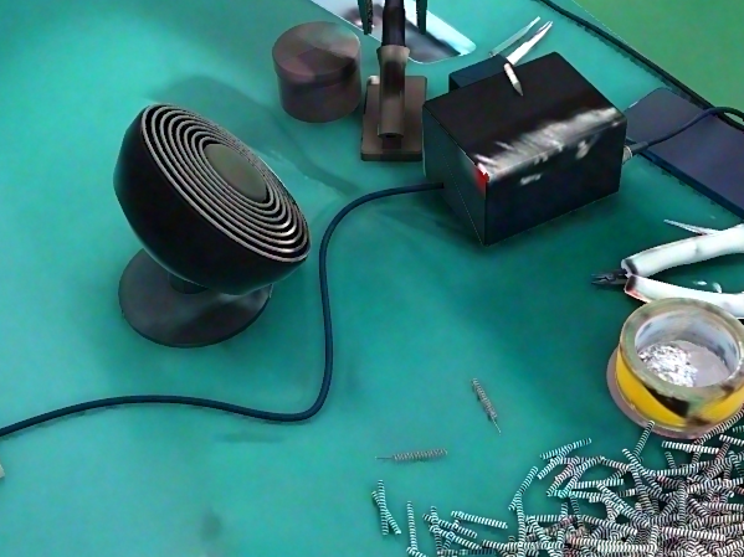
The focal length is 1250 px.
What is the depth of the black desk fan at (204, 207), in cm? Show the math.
Real size ≈ 17.8 cm
Edge pixels: (120, 309), (252, 150)
Size in the image = √((252 - 120)² + (309 - 150)²) = 207 px
Distance = focal length × real size / size in the image = 1250 × 17.8 / 207 = 107.5 cm
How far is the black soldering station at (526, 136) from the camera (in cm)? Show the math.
Real size ≈ 13.8 cm
Edge pixels: (499, 72), (560, 216)
Size in the image = √((560 - 499)² + (216 - 72)²) = 156 px
Distance = focal length × real size / size in the image = 1250 × 13.8 / 156 = 110.6 cm
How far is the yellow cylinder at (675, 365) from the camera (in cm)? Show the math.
Real size ≈ 10.9 cm
Edge pixels: (675, 296), (675, 437)
Size in the image = 437 - 296 = 141 px
Distance = focal length × real size / size in the image = 1250 × 10.9 / 141 = 96.6 cm
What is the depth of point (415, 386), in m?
0.99
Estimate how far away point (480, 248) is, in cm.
109.1
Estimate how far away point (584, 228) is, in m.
1.09
